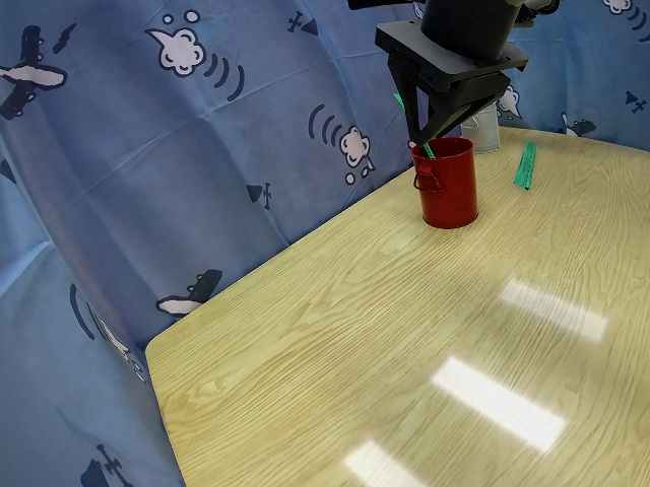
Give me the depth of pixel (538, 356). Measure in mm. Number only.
230
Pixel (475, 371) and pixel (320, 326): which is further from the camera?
pixel (320, 326)
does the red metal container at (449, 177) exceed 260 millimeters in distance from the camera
Yep
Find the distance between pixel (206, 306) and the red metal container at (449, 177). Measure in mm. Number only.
420
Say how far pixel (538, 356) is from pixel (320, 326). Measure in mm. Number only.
249
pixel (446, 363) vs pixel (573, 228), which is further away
pixel (573, 228)
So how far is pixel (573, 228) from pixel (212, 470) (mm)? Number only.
544
